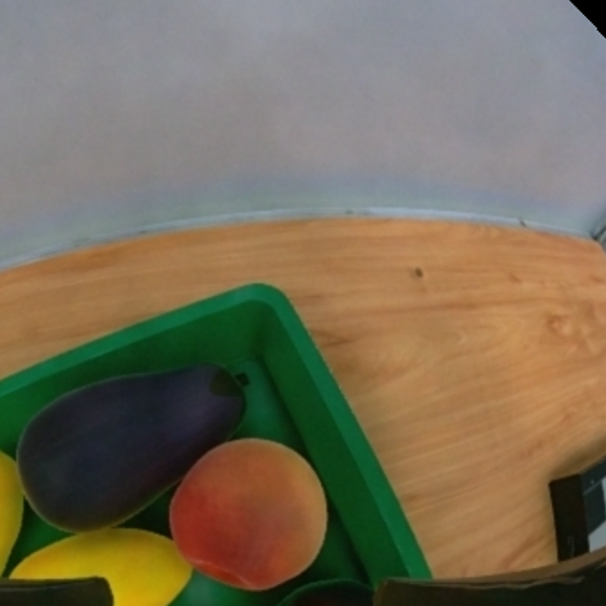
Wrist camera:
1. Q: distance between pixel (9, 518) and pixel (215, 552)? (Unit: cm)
13.3
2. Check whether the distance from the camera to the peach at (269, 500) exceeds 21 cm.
no
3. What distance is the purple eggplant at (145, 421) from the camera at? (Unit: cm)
12.8
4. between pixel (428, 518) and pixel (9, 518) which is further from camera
pixel (428, 518)
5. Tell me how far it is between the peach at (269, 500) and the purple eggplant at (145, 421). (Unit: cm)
6.6
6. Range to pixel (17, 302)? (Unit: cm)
22.3
